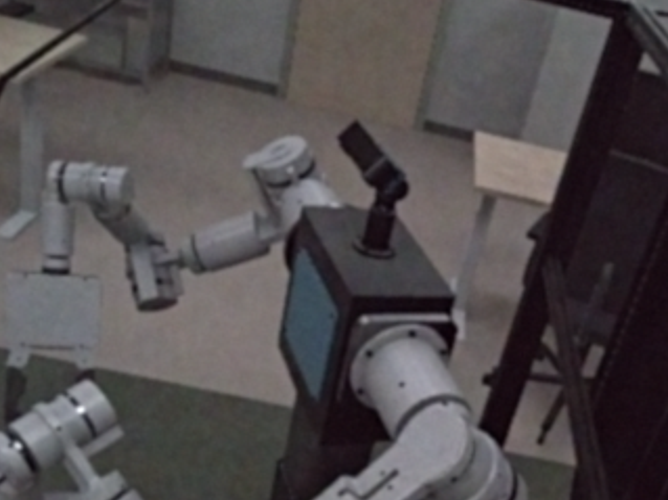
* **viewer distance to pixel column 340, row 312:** 4.2 feet.
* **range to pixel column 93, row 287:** 5.3 feet.
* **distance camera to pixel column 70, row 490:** 8.4 feet.
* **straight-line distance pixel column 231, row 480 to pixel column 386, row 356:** 5.3 feet.
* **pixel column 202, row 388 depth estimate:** 10.2 feet.
